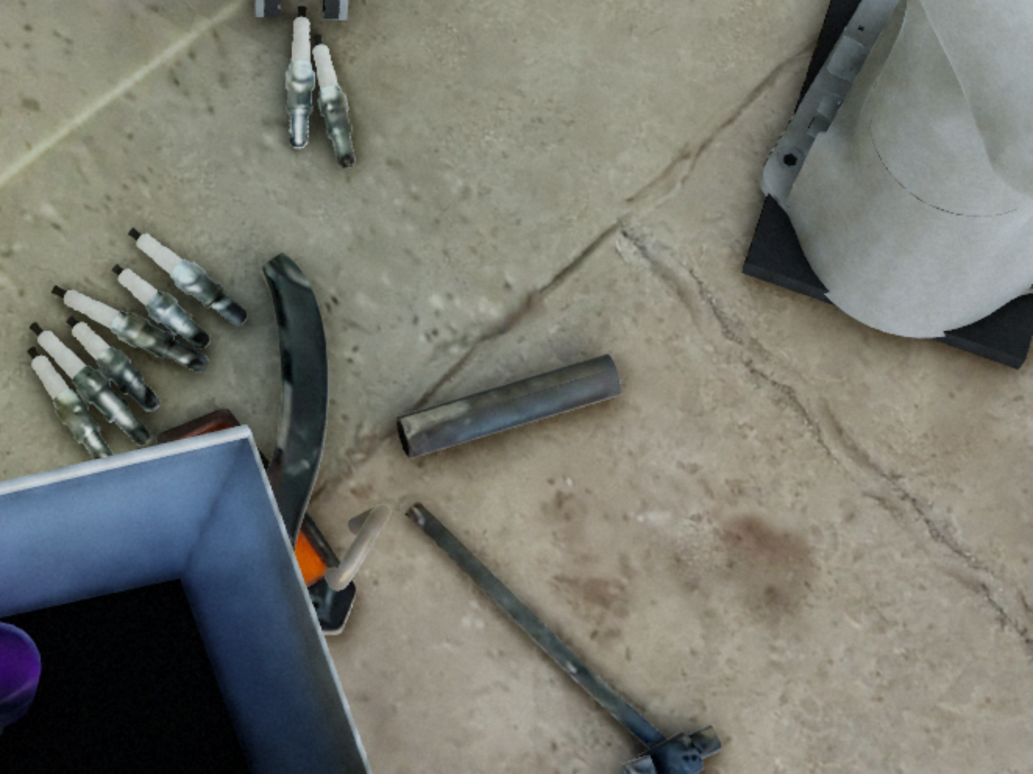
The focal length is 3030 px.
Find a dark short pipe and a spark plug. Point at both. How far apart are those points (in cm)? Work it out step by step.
Dark short pipe: at (423, 439), depth ≈ 169.4 cm
Spark plug: at (297, 81), depth ≈ 178.6 cm
Gap across the image ≈ 21.6 cm
Depth gap = 178.6 - 169.4 = 9.2 cm
Total distance = √(gap across the image² + depth gap²) = √(21.6² + 9.2²) = 23.5 cm
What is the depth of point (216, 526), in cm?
144.8
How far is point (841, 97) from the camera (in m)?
1.806
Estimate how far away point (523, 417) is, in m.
1.709
